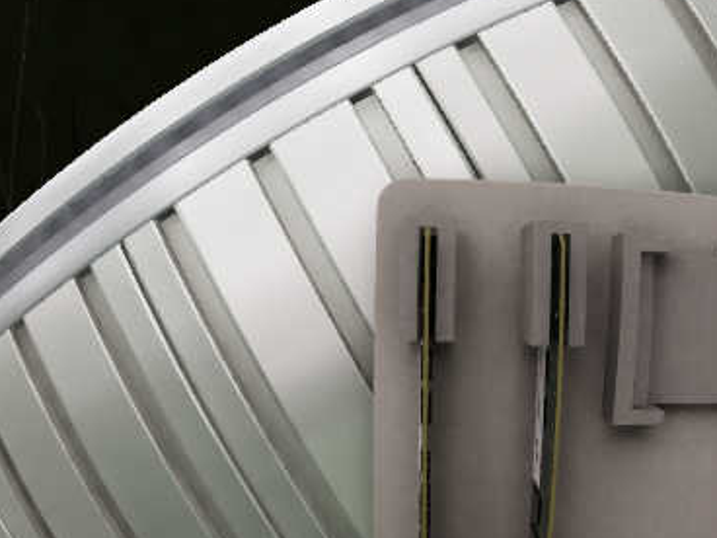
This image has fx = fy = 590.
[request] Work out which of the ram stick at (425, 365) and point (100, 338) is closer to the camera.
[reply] That would be the ram stick at (425, 365).
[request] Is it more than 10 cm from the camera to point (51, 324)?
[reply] yes
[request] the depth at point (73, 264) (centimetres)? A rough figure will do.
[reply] Depth: 21 cm.
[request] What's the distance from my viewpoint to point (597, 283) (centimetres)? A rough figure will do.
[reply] I'd estimate 17 cm.
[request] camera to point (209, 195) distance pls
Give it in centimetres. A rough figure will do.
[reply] I'd say 20 cm.
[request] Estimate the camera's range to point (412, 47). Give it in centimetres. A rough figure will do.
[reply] 19 cm from the camera.
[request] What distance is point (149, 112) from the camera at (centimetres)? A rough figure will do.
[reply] Roughly 20 cm.
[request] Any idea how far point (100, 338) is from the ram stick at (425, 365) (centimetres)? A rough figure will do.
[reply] Close to 12 cm.
